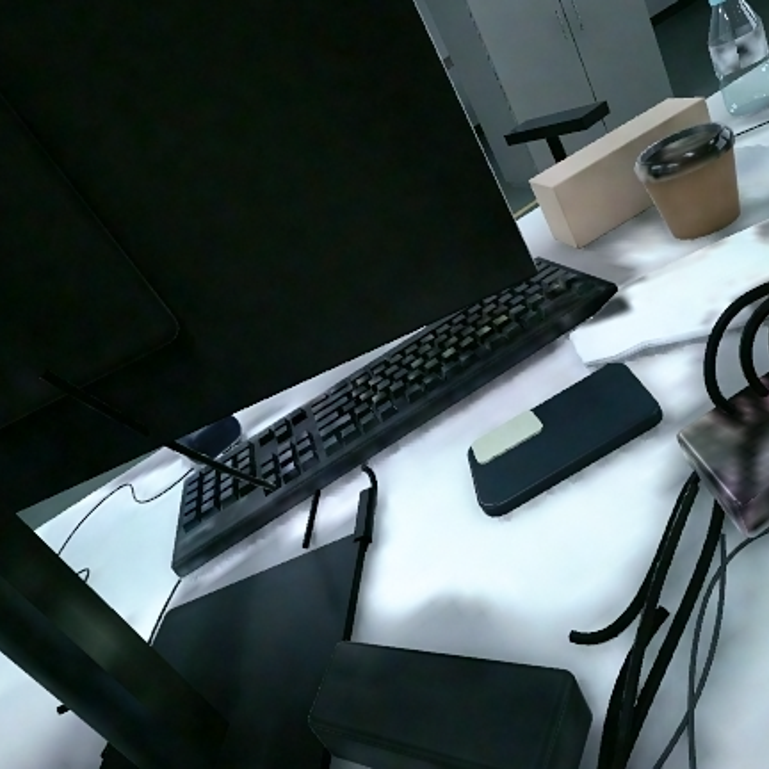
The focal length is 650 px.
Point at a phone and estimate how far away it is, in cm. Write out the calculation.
Location: (622, 406)
Opposite edges: (473, 487), (645, 386)
Size in the image = sqrt((645 - 473)^2 + (487 - 386)^2) = 199 px
True size ≈ 12.6 cm
Distance from the camera = focal length * true size / size in the image = 650 * 12.6 / 199 = 41.2 cm
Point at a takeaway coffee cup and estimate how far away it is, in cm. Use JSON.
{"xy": [704, 182], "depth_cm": 52.8}
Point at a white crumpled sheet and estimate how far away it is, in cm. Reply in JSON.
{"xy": [641, 307], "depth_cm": 49.3}
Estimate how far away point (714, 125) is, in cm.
54.7
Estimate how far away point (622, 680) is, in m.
0.265
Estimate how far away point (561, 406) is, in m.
0.436
